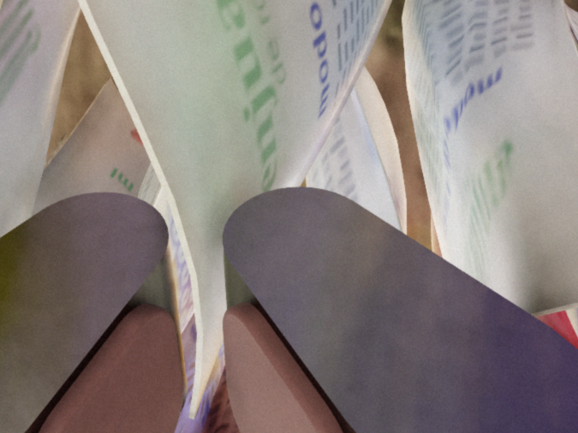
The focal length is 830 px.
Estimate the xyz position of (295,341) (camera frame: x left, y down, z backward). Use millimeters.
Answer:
(-1, 15, -97)

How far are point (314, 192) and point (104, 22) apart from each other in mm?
39

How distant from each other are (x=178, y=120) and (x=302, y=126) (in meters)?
0.053

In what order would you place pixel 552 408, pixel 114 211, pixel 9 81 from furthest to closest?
pixel 9 81 > pixel 114 211 > pixel 552 408

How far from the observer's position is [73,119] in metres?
0.336

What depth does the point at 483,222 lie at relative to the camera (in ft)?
0.518

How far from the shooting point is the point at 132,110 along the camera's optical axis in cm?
9.5

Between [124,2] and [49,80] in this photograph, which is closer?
[124,2]

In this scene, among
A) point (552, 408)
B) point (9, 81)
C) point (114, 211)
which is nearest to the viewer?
point (552, 408)

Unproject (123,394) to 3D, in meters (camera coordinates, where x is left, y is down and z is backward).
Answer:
(0.020, 0.022, -0.101)

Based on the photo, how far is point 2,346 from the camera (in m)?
0.095

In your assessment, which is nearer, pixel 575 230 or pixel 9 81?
pixel 575 230

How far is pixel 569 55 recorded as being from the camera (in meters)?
0.168

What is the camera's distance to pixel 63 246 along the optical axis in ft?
0.355

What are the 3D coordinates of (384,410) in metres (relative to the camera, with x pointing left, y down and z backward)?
(-0.010, 0.021, -0.089)

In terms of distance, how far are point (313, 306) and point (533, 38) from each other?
0.108 metres

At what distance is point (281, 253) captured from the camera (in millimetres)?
107

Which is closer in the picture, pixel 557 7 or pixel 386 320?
pixel 386 320

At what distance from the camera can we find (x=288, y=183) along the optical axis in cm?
16.0

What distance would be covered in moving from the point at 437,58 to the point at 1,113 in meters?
0.104

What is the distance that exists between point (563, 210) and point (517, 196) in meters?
0.014

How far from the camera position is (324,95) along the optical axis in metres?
0.167
